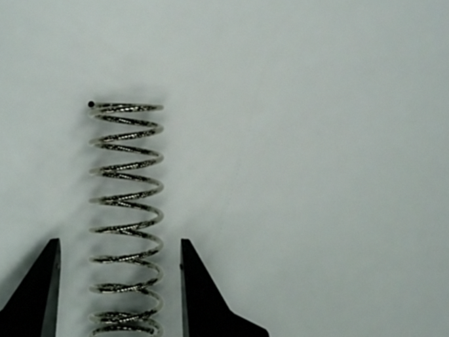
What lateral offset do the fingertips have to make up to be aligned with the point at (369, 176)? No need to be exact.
6cm to the right.

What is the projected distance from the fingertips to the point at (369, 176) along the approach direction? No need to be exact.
2cm.

